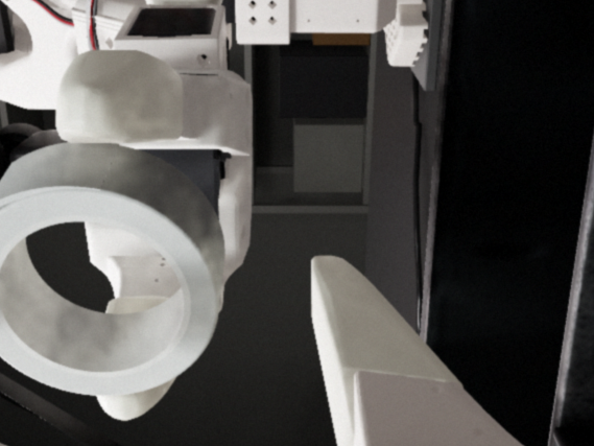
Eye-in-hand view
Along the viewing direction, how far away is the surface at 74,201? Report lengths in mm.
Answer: ~138 millimeters.
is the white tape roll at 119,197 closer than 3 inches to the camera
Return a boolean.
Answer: False
